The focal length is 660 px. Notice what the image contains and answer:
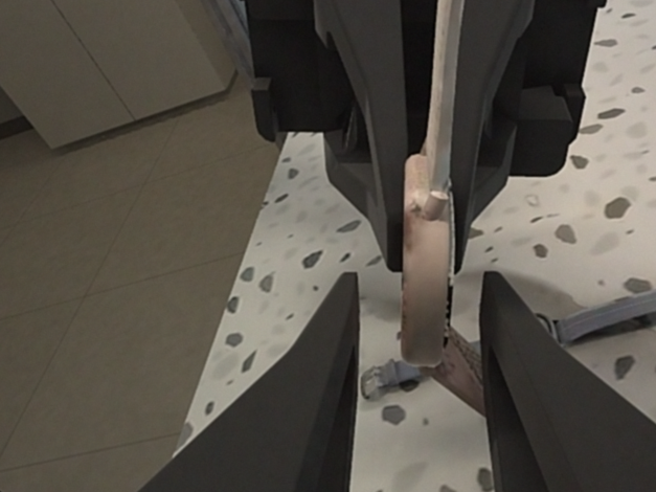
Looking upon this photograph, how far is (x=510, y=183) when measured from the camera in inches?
18.64

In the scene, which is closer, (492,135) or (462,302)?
(492,135)

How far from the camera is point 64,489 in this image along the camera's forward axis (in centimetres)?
154.0

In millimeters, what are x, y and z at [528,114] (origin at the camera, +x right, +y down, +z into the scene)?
(59, -38, 187)

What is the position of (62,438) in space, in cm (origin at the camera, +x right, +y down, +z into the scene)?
(-63.2, 46.2, 167.6)

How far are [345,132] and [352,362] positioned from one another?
8.3 centimetres

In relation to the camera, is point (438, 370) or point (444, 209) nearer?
point (444, 209)

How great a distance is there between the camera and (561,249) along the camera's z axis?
0.403m

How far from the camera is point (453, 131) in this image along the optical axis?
12.8 centimetres

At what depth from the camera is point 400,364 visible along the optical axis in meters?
0.380

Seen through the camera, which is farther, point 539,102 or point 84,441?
point 84,441

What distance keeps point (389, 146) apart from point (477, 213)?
4.2cm

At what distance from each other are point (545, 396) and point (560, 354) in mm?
12

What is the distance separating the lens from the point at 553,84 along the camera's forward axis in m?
0.200

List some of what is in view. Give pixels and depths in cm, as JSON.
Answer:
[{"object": "pink wristwatch", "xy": [431, 295], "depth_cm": 10.1}]

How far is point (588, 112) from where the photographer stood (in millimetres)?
498

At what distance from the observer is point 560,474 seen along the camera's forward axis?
0.077m

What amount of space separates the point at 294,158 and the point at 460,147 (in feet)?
1.698
